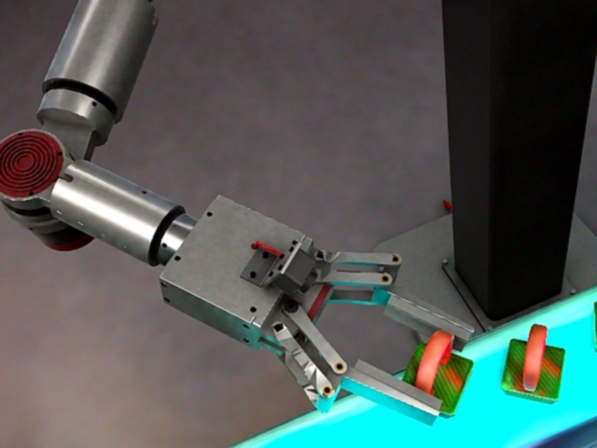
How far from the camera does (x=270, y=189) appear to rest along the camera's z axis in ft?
5.848

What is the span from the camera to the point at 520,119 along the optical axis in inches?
39.36

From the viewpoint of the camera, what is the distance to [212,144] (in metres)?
1.933

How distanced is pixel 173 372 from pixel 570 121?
91.9 centimetres

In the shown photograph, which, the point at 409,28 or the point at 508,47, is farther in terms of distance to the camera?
the point at 409,28

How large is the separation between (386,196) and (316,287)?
1.206 m

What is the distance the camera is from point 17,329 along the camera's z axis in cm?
165.2

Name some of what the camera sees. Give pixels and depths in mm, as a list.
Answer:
- green square block (445, 379): 502 mm

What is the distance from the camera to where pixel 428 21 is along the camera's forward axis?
2.098 metres

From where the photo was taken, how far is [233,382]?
4.777ft

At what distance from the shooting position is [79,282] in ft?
5.601

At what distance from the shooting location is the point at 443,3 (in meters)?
0.992

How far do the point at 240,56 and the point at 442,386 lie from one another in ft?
5.890

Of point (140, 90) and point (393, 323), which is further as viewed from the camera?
point (140, 90)

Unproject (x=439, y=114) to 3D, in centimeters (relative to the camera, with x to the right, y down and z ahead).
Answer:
(36.1, -28.0, 183.9)

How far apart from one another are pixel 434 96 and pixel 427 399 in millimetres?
1508

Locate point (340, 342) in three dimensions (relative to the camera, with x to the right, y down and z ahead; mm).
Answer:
(85, 240, 1468)

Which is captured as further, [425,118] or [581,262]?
[425,118]
